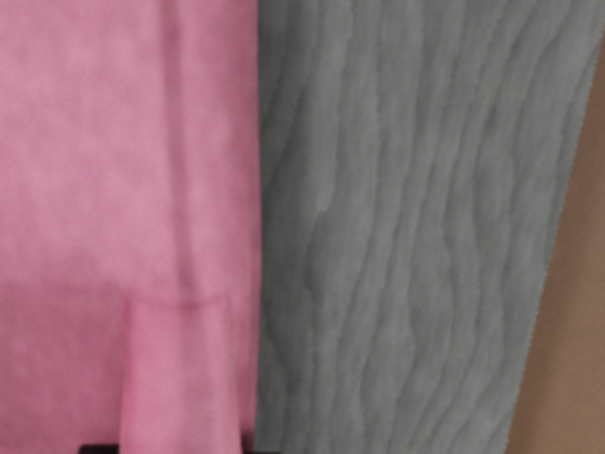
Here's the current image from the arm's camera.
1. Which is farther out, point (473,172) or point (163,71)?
Point (473,172) lies farther out.
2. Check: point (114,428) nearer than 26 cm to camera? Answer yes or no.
yes
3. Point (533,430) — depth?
Depth: 31.1 cm.
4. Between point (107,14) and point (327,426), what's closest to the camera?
Point (107,14) is nearer.
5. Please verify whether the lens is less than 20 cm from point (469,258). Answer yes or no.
yes
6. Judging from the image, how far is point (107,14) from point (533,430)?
They're about 24.3 cm apart.
